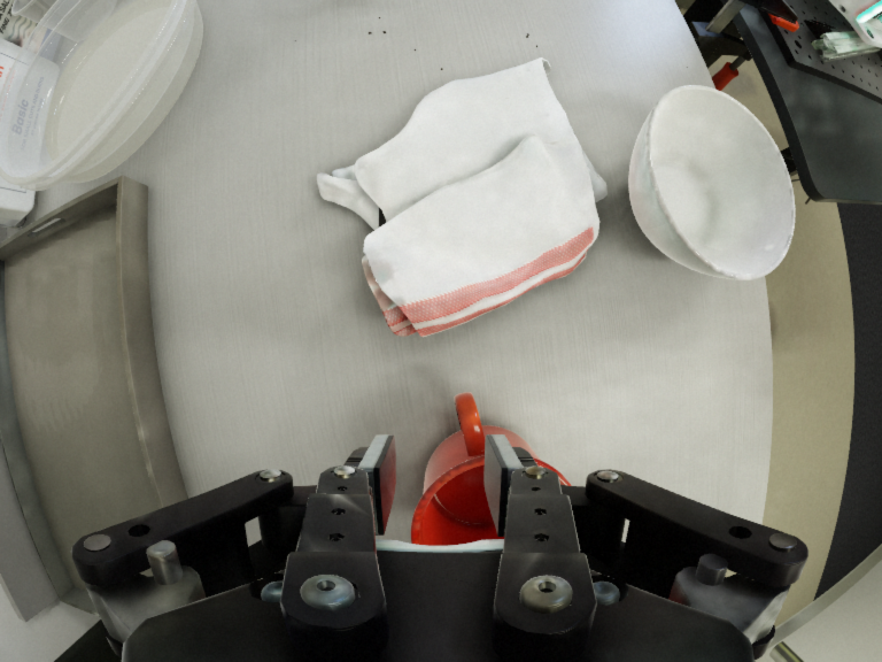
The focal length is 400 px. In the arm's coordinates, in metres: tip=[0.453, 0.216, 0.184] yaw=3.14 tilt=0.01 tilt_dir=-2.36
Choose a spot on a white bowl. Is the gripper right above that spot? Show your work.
White bowl: at (706, 138)
Where the gripper would land: (438, 396)
Gap right in the picture ≈ 0.201 m
Gap up in the picture ≈ 0.189 m
Picture right, in the arm's axes = (cos(yaw), sin(yaw)) = (cos(3.14), sin(3.14)) = (-1.000, 0.002)
Picture up, in the arm's axes = (-sin(yaw), cos(yaw)) = (-0.002, -1.000)
Move = gap right × picture right + gap up × picture up = 0.201 × (-1.000, 0.002) + 0.189 × (-0.002, -1.000) = (-0.201, -0.189) m
New position = tip + move = (0.453, 0.216) + (-0.201, -0.189) = (0.252, 0.027) m
Length of the move = √((-0.201)² + (-0.189)²) = 0.276 m
Lined up (within 0.02 m)? 0.276 ≥ 0.02, so no
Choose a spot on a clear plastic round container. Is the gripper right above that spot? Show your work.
Clear plastic round container: at (156, 84)
Where the gripper would land: (438, 396)
Gap right in the picture ≈ -0.221 m
Gap up in the picture ≈ 0.239 m
Picture right, in the arm's axes = (cos(yaw), sin(yaw)) = (cos(3.14), sin(3.14)) = (-1.000, 0.002)
Picture up, in the arm's axes = (-sin(yaw), cos(yaw)) = (-0.002, -1.000)
Move = gap right × picture right + gap up × picture up = -0.221 × (-1.000, 0.002) + 0.239 × (-0.002, -1.000) = (0.221, -0.239) m
New position = tip + move = (0.453, 0.216) + (0.221, -0.239) = (0.674, -0.023) m
Length of the move = √(0.221² + (-0.239)²) = 0.326 m
Lined up (within 0.02 m)? 0.326 ≥ 0.02, so no
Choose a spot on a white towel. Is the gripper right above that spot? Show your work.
White towel: at (511, 191)
Where the gripper would land: (438, 396)
Gap right in the picture ≈ 0.045 m
Gap up in the picture ≈ 0.130 m
Picture right, in the arm's axes = (cos(yaw), sin(yaw)) = (cos(3.14), sin(3.14)) = (-1.000, 0.002)
Picture up, in the arm's axes = (-sin(yaw), cos(yaw)) = (-0.002, -1.000)
Move = gap right × picture right + gap up × picture up = 0.045 × (-1.000, 0.002) + 0.130 × (-0.002, -1.000) = (-0.045, -0.130) m
New position = tip + move = (0.453, 0.216) + (-0.045, -0.130) = (0.408, 0.086) m
Length of the move = √((-0.045)² + (-0.130)²) = 0.138 m
Lined up (within 0.02 m)? 0.138 ≥ 0.02, so no
